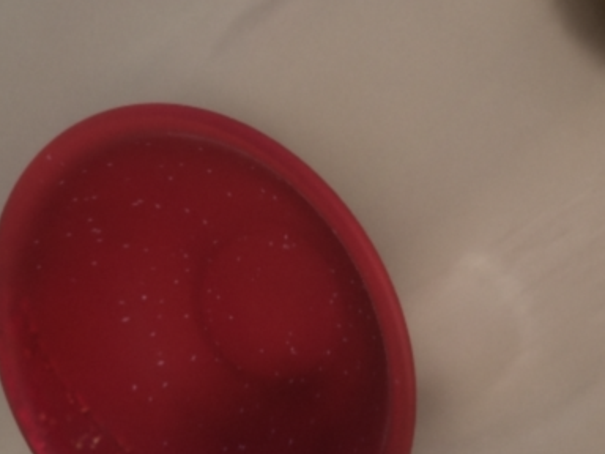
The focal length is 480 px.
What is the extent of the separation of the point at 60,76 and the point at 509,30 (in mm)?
203

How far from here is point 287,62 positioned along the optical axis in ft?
0.623

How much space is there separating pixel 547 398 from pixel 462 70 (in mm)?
123

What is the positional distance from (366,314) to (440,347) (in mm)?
31

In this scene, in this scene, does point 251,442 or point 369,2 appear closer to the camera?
point 369,2

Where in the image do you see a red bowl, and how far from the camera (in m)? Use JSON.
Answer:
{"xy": [249, 361], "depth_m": 0.221}

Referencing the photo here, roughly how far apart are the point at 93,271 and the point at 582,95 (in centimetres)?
20.2

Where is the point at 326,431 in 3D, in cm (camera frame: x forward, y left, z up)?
(19.7, -1.2, -8.2)

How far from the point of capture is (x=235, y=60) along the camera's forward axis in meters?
0.201

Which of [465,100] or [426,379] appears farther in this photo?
[426,379]

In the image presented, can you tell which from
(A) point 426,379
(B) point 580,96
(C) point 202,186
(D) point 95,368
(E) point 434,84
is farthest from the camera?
(D) point 95,368

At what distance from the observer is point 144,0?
21.7 centimetres

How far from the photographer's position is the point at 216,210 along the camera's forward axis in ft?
0.695

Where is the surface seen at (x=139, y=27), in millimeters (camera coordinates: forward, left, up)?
(221, 66, 85)

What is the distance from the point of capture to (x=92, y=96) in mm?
241

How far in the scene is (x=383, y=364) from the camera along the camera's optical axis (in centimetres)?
17.4

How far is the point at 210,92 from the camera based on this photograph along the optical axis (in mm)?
209

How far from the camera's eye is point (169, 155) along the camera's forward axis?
7.38 inches
